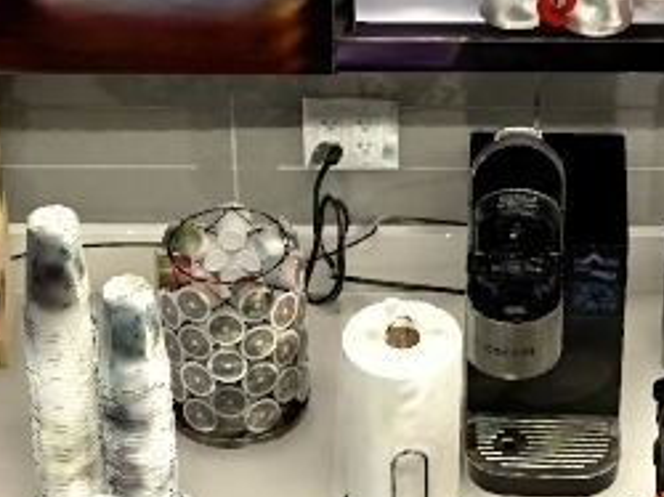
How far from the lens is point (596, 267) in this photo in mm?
3633

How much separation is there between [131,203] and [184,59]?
609mm

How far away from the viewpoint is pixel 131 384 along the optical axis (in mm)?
3514

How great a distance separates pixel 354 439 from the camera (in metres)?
3.538

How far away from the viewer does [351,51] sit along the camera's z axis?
341.0cm

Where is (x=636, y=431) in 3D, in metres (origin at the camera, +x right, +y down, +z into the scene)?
(0.400, 0.241, 3.820)

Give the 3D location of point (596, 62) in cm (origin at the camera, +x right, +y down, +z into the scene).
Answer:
(30.9, -21.8, 340.8)

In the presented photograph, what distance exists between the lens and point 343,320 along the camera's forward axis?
401.0 cm

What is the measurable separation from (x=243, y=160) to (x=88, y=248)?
258 mm

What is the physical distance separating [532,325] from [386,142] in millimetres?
461

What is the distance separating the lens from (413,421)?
3475 millimetres

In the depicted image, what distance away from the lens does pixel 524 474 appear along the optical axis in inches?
145.77

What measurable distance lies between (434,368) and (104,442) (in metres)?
0.450

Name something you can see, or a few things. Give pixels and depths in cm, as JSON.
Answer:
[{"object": "paper towel roll", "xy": [405, 386], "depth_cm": 343.8}, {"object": "black coffee machine", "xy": [567, 291], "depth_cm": 366.0}]

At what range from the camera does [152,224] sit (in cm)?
401.6
